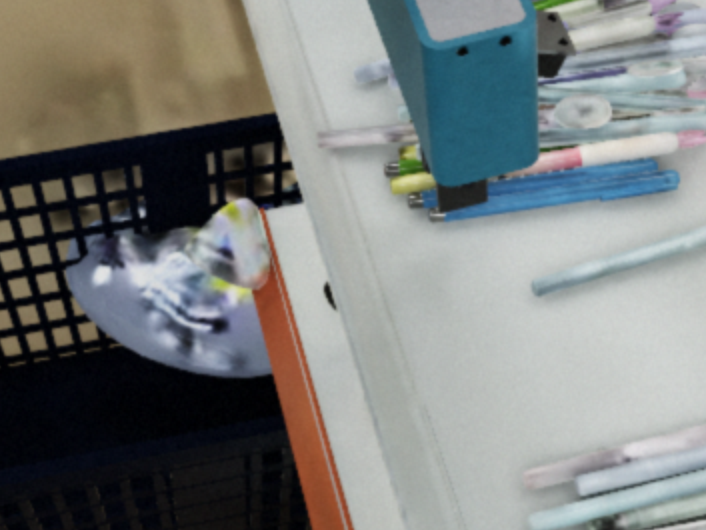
In the actual world, the black basket @ (103, 471) is how far from the bright blue pen @ (593, 193)? I need it in centimetres.
Measured in 3D, the distance from the black basket @ (103, 471) to the bright blue pen @ (593, 193) is 73.3 centimeters.
In the actual world, the spot at pixel (599, 173) is how far from the spot at pixel (545, 285)? I need it in centimetres.
Measured in 3D, the distance from the spot at pixel (599, 173) to the spot at pixel (545, 285) is 7.8 centimeters.
In the actual world, the spot at pixel (425, 137) is how far from the spot at pixel (605, 471)? I need it in centimetres.
Measured in 3D, the distance from the spot at pixel (425, 137) to the spot at pixel (605, 471) is 16.9 centimeters.
In the actual world, the spot at pixel (75, 155) is how far from the spot at pixel (111, 367)? I need it in centimetres.
Measured in 3D, the distance from the spot at pixel (75, 155) to the spot at pixel (111, 367) is 27.2 centimeters.
Identify whichever of the bright blue pen @ (593, 193) and the black basket @ (103, 471) lies farther from the camera.
Comparing how far the bright blue pen @ (593, 193) and the black basket @ (103, 471) are from the camera, the farther is the black basket.
Estimate the distance from the camera to the spot at pixel (545, 285). I need it in centimetres.
The picture puts the spot at pixel (545, 285) at a depth of 84.5 centimeters.
Which has the lower depth value, the spot at pixel (599, 173) or the spot at pixel (425, 137)?
Comparing the spot at pixel (599, 173) and the spot at pixel (425, 137), the smaller distance from the camera belongs to the spot at pixel (425, 137).
the depth at the spot at pixel (605, 471)? I need it in centimetres.
From the lens, the spot at pixel (605, 471) is about 78.0 centimeters away.
